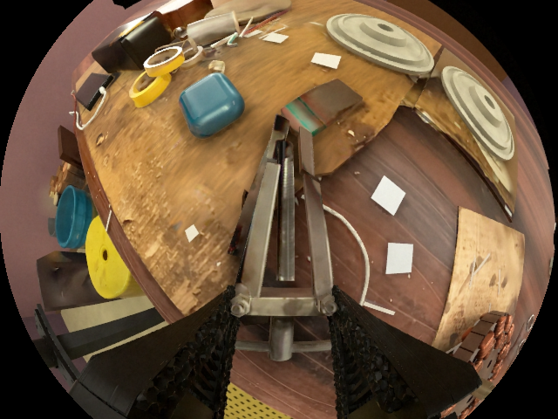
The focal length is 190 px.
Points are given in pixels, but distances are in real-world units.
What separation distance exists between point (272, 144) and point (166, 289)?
0.395 ft

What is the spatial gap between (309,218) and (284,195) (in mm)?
18

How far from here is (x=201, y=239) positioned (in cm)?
11.5

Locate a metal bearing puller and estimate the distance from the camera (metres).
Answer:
(254, 239), 0.091 metres

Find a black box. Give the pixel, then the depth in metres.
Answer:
(123,58), 0.141 metres

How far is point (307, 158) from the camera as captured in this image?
0.362ft

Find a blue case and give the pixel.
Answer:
(210, 115)

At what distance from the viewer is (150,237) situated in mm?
119

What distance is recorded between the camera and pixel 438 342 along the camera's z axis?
87mm

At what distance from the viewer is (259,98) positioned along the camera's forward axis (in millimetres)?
133

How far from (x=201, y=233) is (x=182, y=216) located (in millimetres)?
20

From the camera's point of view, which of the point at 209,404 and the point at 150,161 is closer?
the point at 209,404

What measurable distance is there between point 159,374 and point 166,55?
0.259 meters

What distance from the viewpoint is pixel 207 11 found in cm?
17.6

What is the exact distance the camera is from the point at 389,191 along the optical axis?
0.373 ft

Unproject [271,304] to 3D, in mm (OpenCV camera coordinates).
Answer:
(-3, 44, 82)

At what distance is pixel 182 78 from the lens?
15.0cm

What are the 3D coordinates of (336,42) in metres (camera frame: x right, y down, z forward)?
(0.061, -0.174, 0.142)

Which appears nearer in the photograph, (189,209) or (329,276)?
(329,276)

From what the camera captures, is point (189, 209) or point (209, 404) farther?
point (189, 209)
